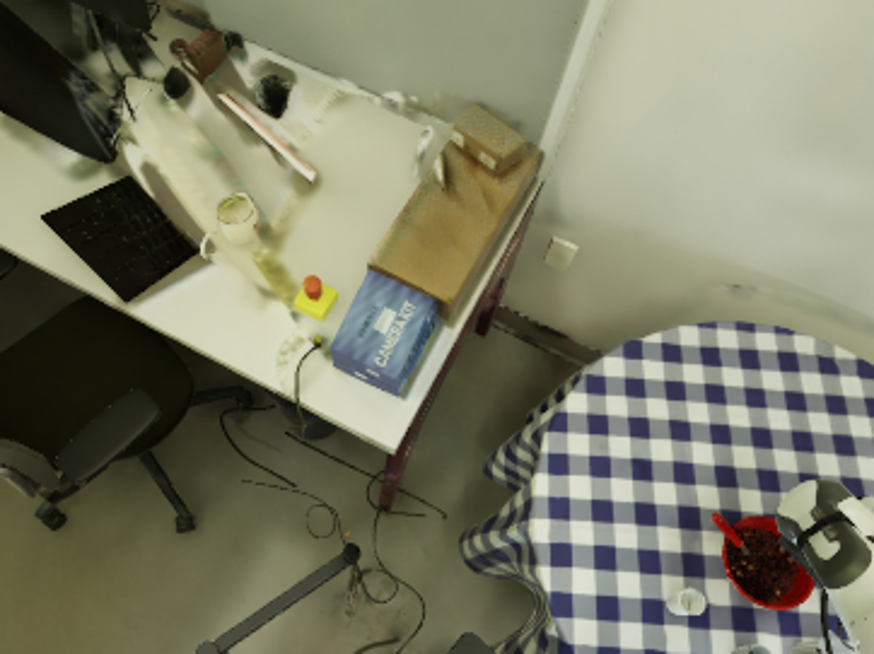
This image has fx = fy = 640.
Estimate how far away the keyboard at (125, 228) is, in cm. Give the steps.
Actual span ≈ 20.2 cm
Edge pixels: (89, 265), (154, 200)
Span in the image = sqrt((154 - 89)^2 + (265 - 200)^2) = 92 px
Distance from the camera = focal length * actual span / span in the image = 640 * 20.2 / 92 = 140.5 cm
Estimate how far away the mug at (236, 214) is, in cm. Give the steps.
Actual span ≈ 10.4 cm
Edge pixels: (236, 193), (236, 243)
Span in the image = 243 - 193 = 50 px
Distance from the camera = focal length * actual span / span in the image = 640 * 10.4 / 50 = 133.1 cm
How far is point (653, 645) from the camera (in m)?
1.13
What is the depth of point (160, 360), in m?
1.65
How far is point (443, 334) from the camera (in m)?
1.35
